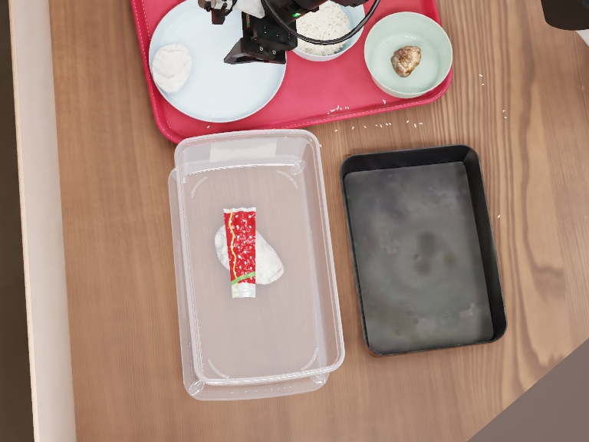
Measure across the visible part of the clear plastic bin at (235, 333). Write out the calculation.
Physical span ≈ 32.5 cm
Opposite edges: (246, 130), (271, 382)
Span in the image = √((271 − 246)² + (382 − 130)²) = 253 px
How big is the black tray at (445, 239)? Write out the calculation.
Physical span ≈ 27.0 cm
Opposite edges: (408, 148), (438, 350)
Span in the image = √((438 − 408)² + (350 − 148)²) = 204 px
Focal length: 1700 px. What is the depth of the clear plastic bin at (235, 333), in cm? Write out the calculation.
Depth = focal length × physical span ÷ span in the image = 1700 × 32.5 ÷ 253 = 218.4 cm
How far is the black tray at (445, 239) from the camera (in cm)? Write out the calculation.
Depth = focal length × physical span ÷ span in the image = 1700 × 27.0 ÷ 204 = 225.0 cm
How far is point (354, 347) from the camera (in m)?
2.215
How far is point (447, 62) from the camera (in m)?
2.291
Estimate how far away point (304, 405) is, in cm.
218.9
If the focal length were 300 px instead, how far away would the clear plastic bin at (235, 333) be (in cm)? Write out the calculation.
Depth = focal length × physical span ÷ span in the image = 300 × 32.5 ÷ 253 = 38.5 cm
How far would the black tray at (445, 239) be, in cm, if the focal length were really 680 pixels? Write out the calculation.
Depth = focal length × physical span ÷ span in the image = 680 × 27.0 ÷ 204 = 90.0 cm
